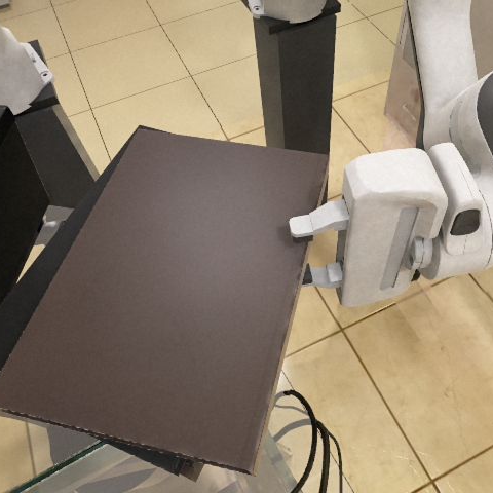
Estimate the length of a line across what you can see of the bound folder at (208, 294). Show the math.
Actual size ≈ 21.6 cm
Endpoints: (64, 258), (293, 316)
Apparent size = sqrt((293 - 64)^2 + (316 - 258)^2) = 236 px
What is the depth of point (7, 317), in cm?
42.3
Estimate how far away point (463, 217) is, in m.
0.359
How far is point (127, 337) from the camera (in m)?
0.378
